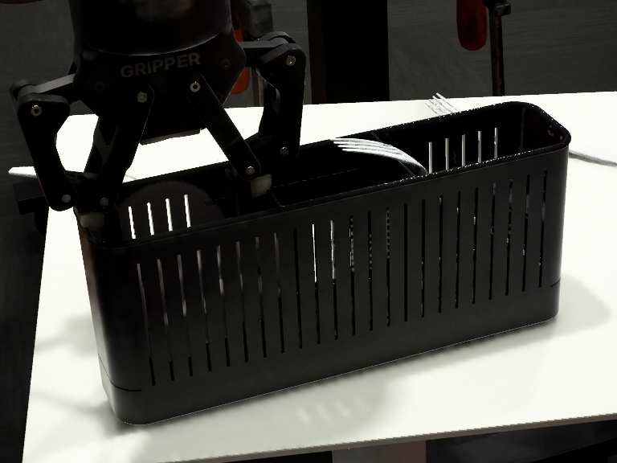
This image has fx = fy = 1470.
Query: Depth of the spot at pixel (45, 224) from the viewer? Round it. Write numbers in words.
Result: ninety-one inches
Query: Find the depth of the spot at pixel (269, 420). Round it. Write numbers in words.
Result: thirty inches
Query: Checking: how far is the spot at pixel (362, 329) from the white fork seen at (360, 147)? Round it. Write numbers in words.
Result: four inches
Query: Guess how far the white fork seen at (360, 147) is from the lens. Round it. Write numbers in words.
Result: thirty inches
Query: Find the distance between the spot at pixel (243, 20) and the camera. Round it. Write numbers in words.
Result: forty-eight inches
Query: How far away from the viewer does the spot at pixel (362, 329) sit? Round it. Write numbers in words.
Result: thirty-one inches
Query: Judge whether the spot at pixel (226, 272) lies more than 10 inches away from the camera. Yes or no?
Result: yes
